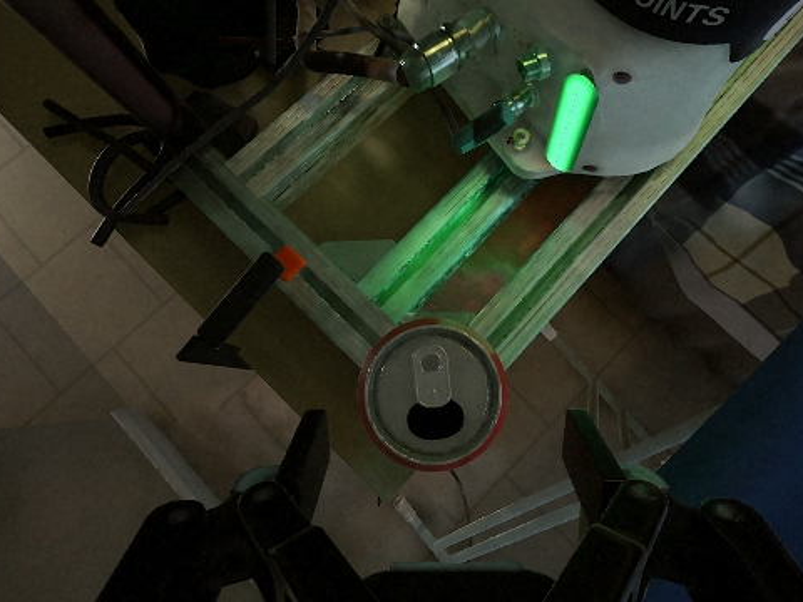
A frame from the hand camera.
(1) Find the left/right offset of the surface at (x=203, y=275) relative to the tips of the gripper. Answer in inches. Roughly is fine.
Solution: 7 inches to the left
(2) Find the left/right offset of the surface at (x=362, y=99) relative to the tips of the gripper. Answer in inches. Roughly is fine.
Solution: 2 inches to the left
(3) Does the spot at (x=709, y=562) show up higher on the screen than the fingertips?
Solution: no
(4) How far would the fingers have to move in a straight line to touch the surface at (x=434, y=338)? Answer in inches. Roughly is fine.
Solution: approximately 1 inch
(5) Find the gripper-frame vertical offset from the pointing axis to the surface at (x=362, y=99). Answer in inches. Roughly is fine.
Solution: 5 inches up
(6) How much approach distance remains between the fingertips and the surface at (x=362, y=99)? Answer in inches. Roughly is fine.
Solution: approximately 8 inches
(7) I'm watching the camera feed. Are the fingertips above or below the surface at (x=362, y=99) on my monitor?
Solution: below
